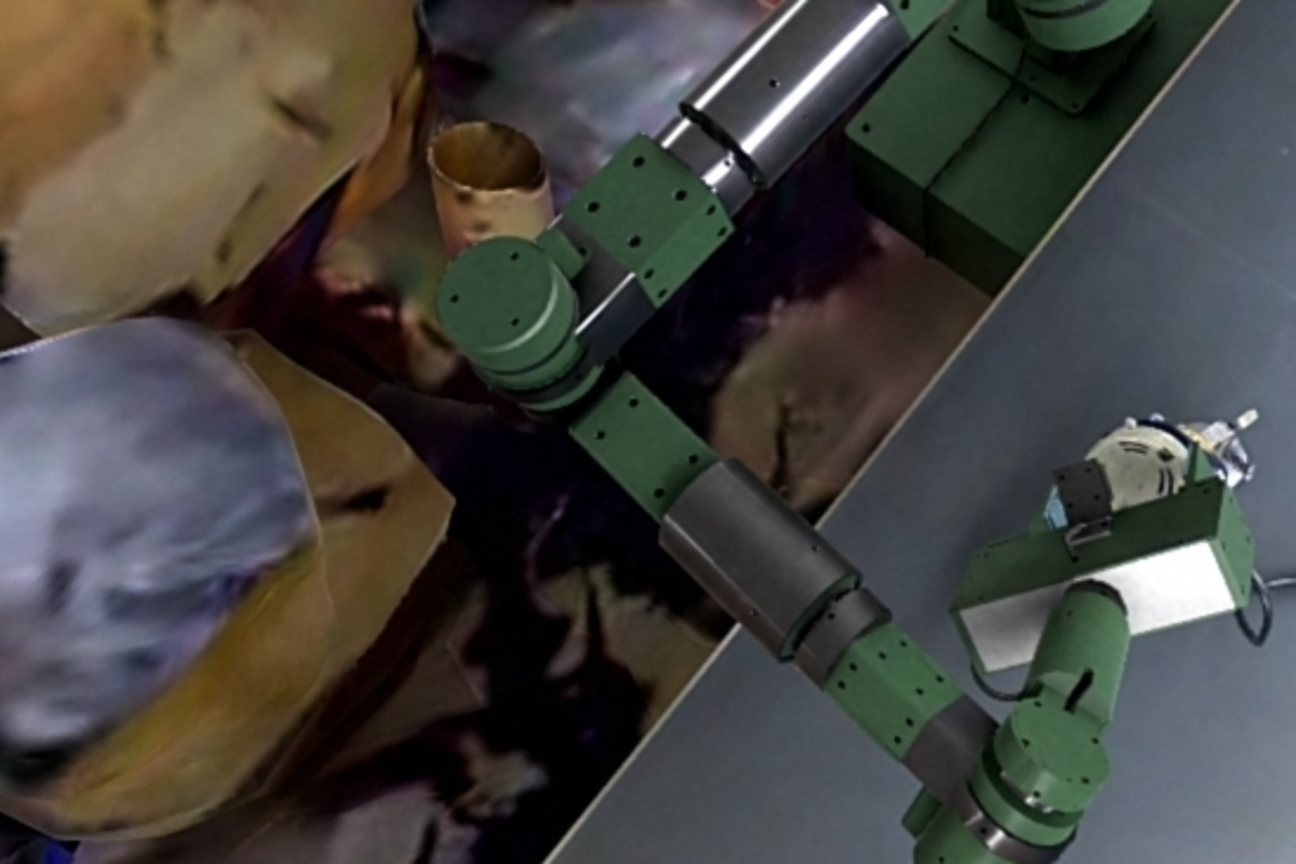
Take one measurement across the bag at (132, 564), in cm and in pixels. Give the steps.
Actual span ~ 45.1 cm
Edge pixels: (132, 318), (132, 788)
Span in the image = 788 - 318 = 470 px
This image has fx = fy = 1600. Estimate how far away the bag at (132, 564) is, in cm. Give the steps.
Depth = focal length * actual span / span in the image = 1600 * 45.1 / 470 = 153.5 cm
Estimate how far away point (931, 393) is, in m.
1.221
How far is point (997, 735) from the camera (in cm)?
72.9
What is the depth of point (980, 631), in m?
0.872
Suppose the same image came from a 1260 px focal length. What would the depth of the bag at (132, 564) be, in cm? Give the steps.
Depth = focal length * actual span / span in the image = 1260 * 45.1 / 470 = 120.9 cm
